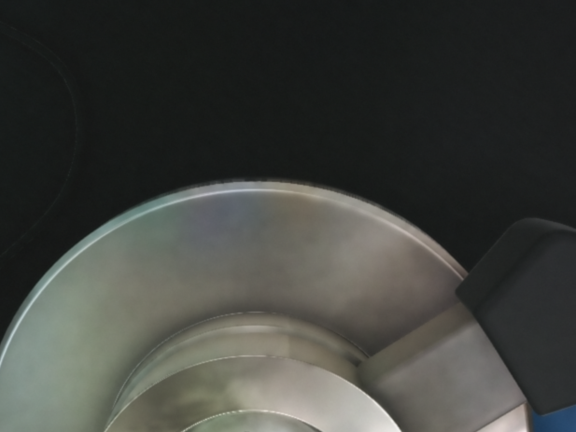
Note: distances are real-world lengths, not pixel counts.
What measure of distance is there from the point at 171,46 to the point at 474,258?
0.14 metres

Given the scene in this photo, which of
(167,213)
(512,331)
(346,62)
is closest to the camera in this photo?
(512,331)

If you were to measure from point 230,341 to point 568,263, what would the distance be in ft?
0.25

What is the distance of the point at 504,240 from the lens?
0.16 metres

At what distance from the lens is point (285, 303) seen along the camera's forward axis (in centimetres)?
17.2

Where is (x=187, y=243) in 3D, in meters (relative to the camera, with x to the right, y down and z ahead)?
(-0.025, 0.007, 0.169)

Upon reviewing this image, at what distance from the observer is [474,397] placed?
152 mm

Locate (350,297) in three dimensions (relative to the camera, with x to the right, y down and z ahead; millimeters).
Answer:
(16, 20, 172)

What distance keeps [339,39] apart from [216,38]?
45mm

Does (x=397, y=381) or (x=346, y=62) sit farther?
(x=346, y=62)

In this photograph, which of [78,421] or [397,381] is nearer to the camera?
[397,381]

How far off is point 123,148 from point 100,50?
0.120ft

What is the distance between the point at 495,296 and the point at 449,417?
29 millimetres

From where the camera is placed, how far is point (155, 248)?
16.9 cm

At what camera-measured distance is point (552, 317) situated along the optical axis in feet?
0.48

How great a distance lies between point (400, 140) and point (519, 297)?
121 mm

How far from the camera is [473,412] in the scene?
0.500ft

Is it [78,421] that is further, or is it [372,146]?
[372,146]

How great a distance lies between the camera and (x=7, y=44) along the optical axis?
251 mm

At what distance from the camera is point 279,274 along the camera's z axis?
17.1cm

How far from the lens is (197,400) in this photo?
0.15 meters

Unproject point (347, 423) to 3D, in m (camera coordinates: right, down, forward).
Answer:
(0.013, 0.045, 0.148)

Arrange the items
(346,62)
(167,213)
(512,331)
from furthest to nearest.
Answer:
(346,62) > (167,213) > (512,331)
